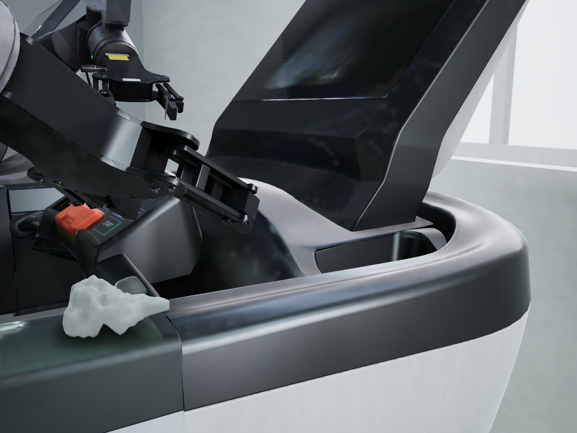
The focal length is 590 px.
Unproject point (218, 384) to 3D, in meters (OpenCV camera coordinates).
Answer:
(-0.049, 0.117, 0.416)

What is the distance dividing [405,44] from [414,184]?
20.2cm

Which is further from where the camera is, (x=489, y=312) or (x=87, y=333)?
(x=489, y=312)

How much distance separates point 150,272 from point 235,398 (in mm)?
311

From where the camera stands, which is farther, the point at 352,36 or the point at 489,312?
the point at 352,36

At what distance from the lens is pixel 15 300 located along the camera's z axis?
3.734 feet

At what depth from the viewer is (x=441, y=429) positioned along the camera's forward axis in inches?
22.45

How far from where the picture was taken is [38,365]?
1.168 ft

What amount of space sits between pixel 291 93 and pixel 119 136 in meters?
0.752

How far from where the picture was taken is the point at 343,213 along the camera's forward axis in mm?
751

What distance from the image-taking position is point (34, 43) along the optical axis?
0.696ft

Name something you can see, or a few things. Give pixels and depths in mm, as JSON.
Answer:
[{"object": "red emergency stop key", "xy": [84, 215], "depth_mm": 782}, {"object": "crumpled white wipe", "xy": [98, 305], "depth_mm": 384}]

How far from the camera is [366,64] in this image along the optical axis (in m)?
0.868

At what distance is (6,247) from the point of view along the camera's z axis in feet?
3.641

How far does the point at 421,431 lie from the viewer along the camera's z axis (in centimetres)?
55.2

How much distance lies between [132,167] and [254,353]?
0.719 feet

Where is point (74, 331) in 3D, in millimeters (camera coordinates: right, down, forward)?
(-136, 73, 377)

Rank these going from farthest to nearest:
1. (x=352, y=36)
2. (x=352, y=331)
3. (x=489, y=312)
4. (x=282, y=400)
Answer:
(x=352, y=36) → (x=489, y=312) → (x=352, y=331) → (x=282, y=400)
